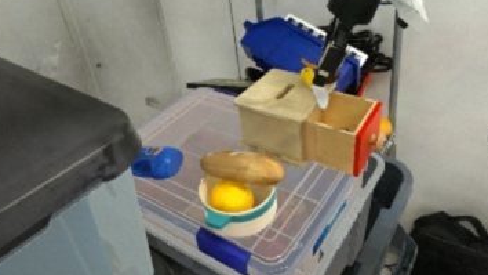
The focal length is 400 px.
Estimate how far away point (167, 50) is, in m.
1.957
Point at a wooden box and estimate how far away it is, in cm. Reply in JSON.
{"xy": [269, 115], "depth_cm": 71.7}
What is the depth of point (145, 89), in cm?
189.2
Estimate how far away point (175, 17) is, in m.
1.816
